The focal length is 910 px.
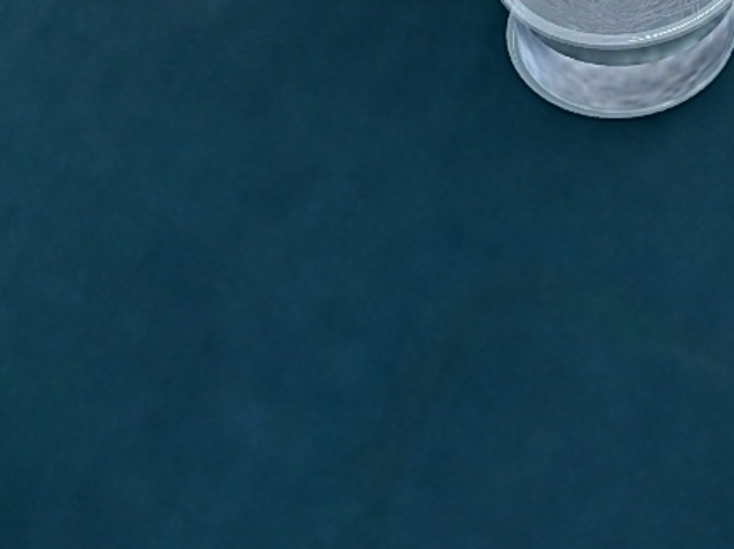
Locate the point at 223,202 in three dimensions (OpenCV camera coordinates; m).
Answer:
(-0.036, -0.018, 0.228)

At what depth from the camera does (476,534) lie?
0.182 metres

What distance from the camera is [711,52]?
199 millimetres

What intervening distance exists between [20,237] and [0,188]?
0.018 m

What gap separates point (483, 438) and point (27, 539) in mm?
102

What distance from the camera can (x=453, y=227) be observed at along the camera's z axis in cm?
21.0

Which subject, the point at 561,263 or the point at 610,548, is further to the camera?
the point at 561,263

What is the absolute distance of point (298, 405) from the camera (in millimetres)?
201

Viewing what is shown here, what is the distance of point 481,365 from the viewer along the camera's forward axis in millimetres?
195

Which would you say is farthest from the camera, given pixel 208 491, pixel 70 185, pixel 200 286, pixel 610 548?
pixel 70 185

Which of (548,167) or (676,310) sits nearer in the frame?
(676,310)

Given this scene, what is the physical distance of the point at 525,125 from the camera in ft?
0.712

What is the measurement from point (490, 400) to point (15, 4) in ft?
0.637

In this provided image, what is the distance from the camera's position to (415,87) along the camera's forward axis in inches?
9.02

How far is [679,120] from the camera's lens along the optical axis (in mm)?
208

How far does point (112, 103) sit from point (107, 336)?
0.070 metres

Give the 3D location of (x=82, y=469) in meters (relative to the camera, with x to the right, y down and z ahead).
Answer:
(-0.064, 0.044, 0.207)

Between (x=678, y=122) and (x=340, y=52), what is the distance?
0.289 ft

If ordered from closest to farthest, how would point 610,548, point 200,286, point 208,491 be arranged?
point 610,548, point 208,491, point 200,286

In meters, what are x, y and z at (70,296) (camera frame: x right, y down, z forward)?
(-0.074, 0.005, 0.227)

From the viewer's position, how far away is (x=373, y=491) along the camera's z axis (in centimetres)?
19.0

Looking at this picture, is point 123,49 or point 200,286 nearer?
point 200,286

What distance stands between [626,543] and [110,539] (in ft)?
0.348
